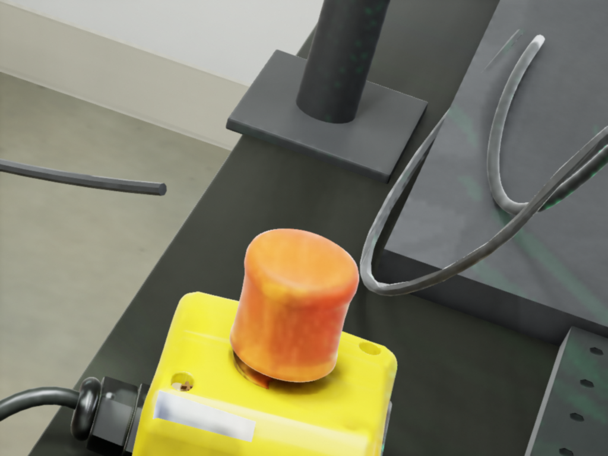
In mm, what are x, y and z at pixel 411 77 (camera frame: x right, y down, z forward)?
(50, -71, 1126)

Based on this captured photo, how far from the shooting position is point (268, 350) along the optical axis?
2.503 feet

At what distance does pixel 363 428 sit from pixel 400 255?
0.194 meters

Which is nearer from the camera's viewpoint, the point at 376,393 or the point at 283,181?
the point at 376,393

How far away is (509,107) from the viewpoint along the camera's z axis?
108.9 centimetres

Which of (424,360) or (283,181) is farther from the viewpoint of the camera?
(283,181)

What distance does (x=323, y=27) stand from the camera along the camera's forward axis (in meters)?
1.040

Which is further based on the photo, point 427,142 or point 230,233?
point 427,142

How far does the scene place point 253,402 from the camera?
2.514 feet

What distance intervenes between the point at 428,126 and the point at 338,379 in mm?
319

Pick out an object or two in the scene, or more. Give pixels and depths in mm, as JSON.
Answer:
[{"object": "emergency stop button", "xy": [285, 333], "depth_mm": 759}]

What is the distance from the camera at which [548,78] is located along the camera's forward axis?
1.126 metres

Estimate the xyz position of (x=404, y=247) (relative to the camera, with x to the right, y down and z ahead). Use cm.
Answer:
(4.0, 0.8, 95.7)

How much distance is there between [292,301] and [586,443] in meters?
0.176

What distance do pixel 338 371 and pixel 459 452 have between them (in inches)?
3.97

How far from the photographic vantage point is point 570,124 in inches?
42.91

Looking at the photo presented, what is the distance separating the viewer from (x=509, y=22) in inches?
46.08

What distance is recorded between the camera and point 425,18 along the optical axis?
3.892 feet
